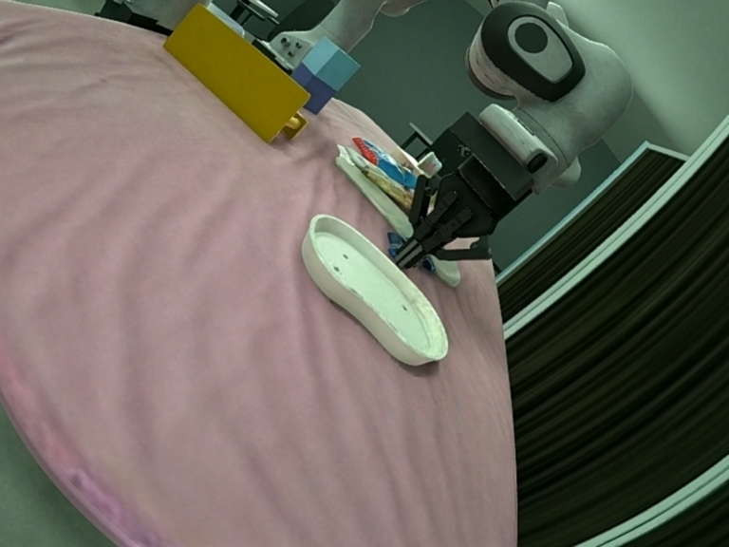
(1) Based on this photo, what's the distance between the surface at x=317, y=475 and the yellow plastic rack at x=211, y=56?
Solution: 46.1 centimeters
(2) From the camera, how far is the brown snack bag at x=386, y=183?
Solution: 60.8 centimeters
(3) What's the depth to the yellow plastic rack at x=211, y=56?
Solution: 37.7 centimeters
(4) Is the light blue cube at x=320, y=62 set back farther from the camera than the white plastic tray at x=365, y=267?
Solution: Yes
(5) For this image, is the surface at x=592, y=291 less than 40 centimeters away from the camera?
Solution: No
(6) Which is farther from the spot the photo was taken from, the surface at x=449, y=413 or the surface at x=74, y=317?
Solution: The surface at x=449, y=413
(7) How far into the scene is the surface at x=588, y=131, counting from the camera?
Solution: 30.2 centimeters
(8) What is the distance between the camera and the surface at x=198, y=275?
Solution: 19.5 centimeters
